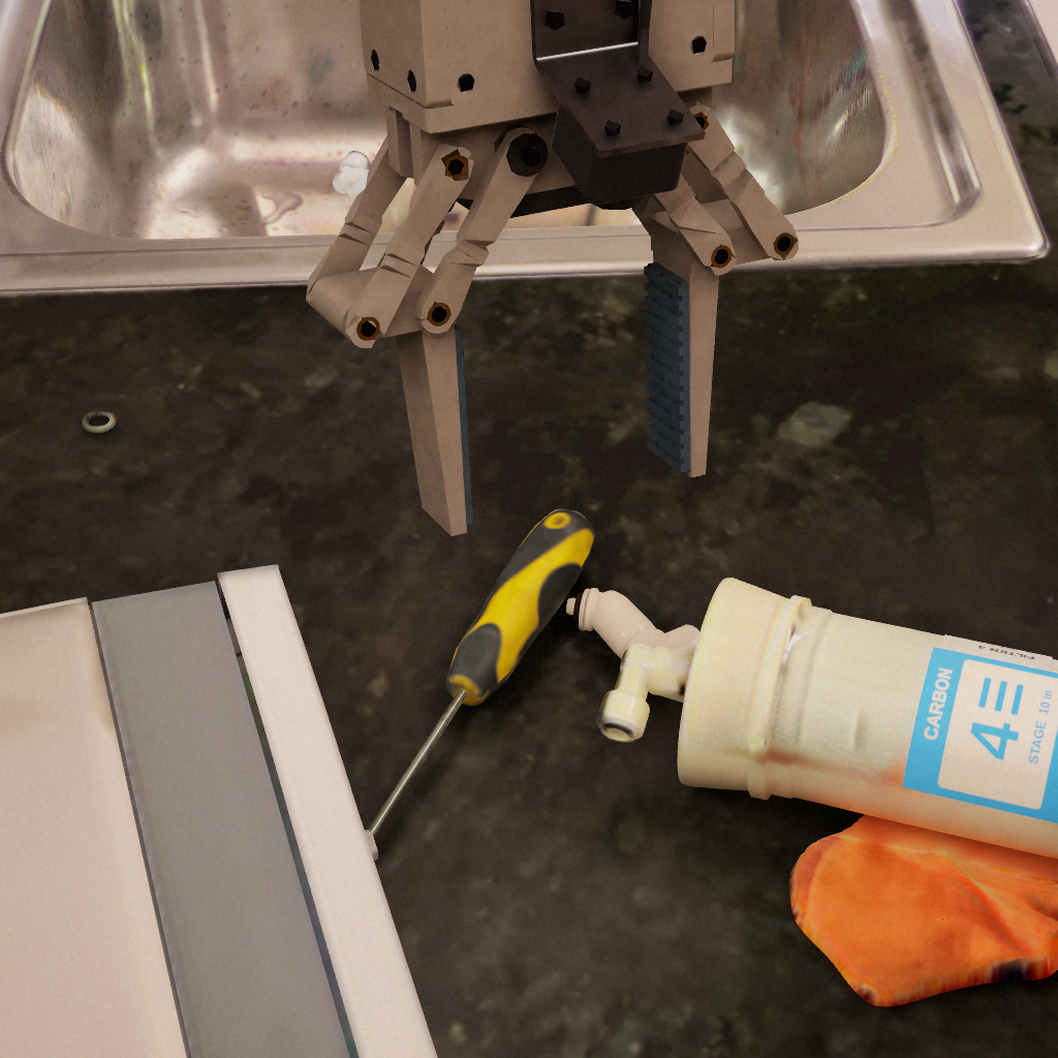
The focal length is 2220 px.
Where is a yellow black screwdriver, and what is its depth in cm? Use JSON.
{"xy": [508, 612], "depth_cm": 71.2}
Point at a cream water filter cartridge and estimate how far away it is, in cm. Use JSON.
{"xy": [982, 717], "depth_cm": 62.3}
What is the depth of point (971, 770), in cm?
62.2
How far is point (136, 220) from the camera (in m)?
1.210
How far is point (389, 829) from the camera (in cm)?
67.0
